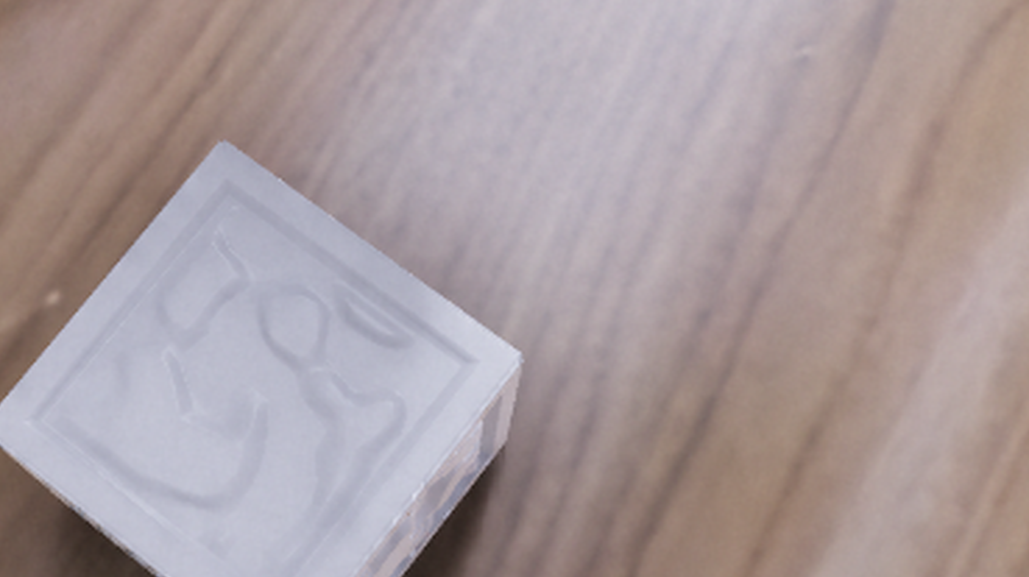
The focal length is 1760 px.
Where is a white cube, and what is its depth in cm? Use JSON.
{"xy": [252, 341], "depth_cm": 23.6}
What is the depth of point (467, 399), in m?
0.230
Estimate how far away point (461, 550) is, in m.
0.278
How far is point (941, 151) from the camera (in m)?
0.288
